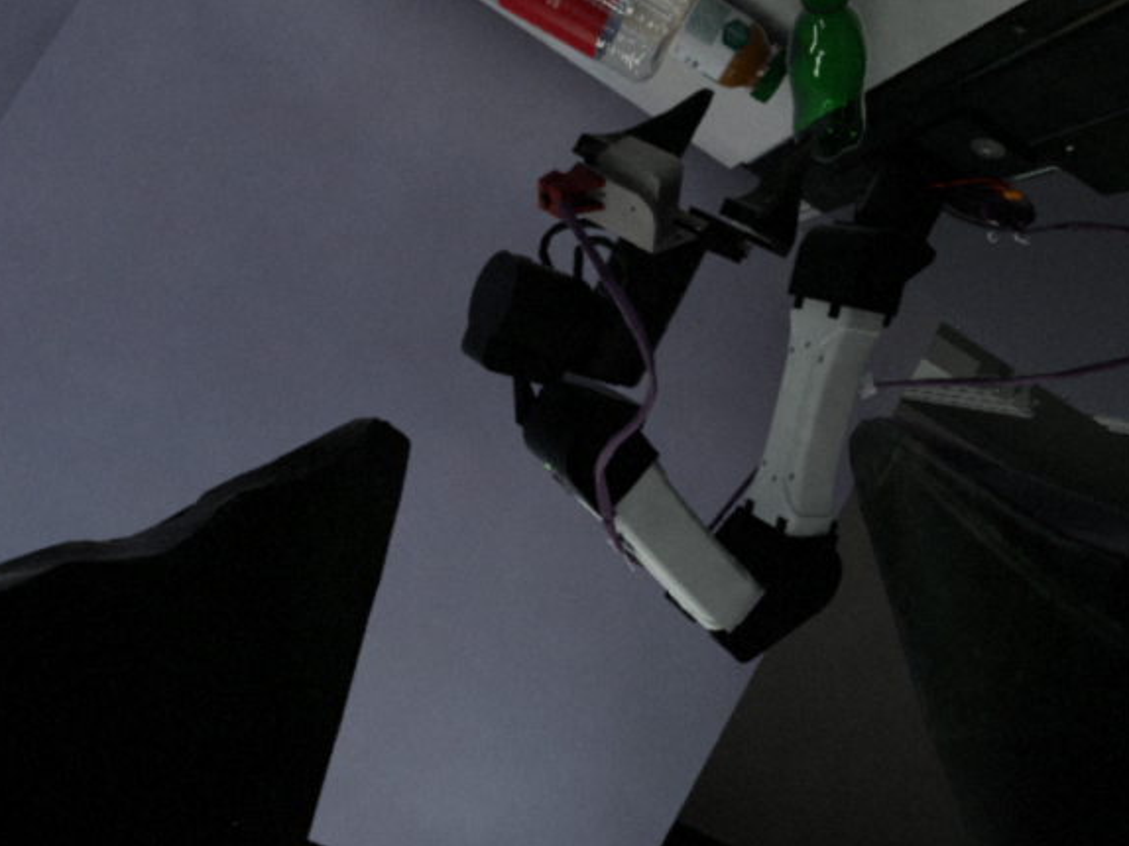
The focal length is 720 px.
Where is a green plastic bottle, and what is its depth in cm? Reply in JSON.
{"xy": [834, 77], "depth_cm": 49.1}
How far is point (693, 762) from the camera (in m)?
0.912
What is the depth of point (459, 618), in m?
0.854
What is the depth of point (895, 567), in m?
0.124
